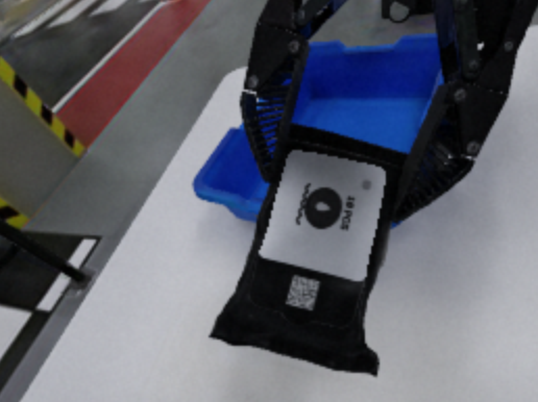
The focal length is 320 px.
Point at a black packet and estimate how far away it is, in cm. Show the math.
Location: (328, 184)
Edges: (292, 358), (346, 135)
Size in the image = sqrt((346 - 292)^2 + (358 - 135)^2) = 229 px
Physical size ≈ 13.0 cm
Distance = focal length * physical size / size in the image = 320 * 13.0 / 229 = 18.2 cm
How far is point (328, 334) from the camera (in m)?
0.149
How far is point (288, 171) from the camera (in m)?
0.173
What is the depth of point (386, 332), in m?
0.294
